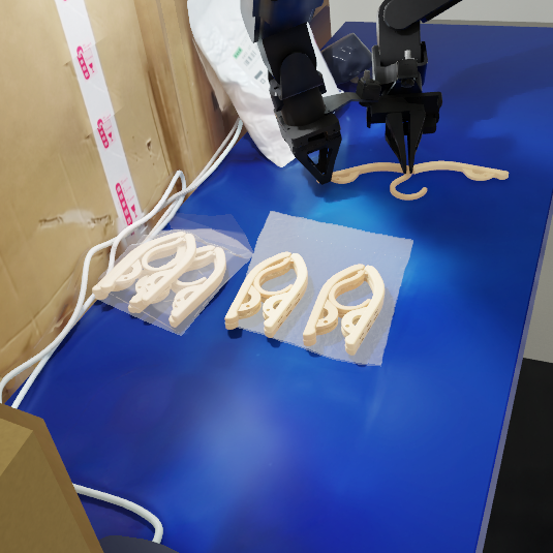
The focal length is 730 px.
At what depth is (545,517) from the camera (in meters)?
1.128

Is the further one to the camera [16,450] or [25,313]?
[25,313]

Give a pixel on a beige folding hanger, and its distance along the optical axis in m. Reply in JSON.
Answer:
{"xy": [279, 313], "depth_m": 0.780}

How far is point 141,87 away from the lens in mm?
937

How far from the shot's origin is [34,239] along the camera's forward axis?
798 millimetres

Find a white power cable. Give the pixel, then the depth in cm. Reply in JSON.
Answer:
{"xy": [72, 321], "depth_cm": 82.1}

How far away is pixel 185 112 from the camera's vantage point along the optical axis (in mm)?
1024

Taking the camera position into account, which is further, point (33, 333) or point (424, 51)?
point (424, 51)

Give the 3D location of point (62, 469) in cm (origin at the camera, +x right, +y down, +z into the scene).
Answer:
(-9.8, 8.8, 33.6)

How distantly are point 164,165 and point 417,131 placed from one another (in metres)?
0.349

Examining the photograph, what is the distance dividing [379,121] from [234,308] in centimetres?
41.3

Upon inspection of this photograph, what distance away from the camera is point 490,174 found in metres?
0.979

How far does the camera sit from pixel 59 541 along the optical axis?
33.6cm

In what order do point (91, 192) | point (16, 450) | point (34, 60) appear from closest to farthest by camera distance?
1. point (16, 450)
2. point (34, 60)
3. point (91, 192)

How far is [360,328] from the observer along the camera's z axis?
748 millimetres

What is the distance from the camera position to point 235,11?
105.1cm

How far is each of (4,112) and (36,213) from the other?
116 mm

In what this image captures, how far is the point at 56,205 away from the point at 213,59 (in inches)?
13.09

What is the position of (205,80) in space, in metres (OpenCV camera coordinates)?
(-0.104, -0.286, 1.064)
